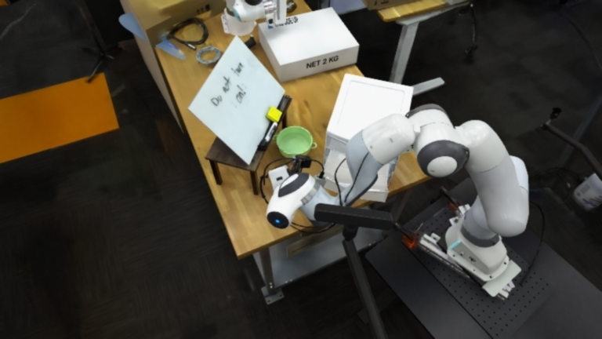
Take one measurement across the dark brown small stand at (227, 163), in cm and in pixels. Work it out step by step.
True size ≈ 20.2 cm
Endpoints: (205, 157), (256, 171)
Size in pixels = √((256 - 205)² + (171 - 157)²) = 53 px
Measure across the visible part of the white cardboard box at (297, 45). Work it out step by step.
True size ≈ 44.4 cm
Endpoints: (265, 54), (350, 32)
Size in pixels = √((350 - 265)² + (54 - 32)²) = 88 px
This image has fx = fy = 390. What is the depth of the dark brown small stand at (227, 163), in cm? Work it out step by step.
Depth = focal length · true size / size in pixels = 390 · 20.2 / 53 = 148.6 cm
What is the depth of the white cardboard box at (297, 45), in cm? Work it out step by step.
Depth = focal length · true size / size in pixels = 390 · 44.4 / 88 = 196.8 cm
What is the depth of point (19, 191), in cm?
242.5
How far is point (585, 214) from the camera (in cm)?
237.6
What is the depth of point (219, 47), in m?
2.111
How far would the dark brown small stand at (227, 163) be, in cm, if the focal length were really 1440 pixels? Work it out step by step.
Depth = focal length · true size / size in pixels = 1440 · 20.2 / 53 = 548.8 cm
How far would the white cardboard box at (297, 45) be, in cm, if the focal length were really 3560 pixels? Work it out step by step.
Depth = focal length · true size / size in pixels = 3560 · 44.4 / 88 = 1796.2 cm
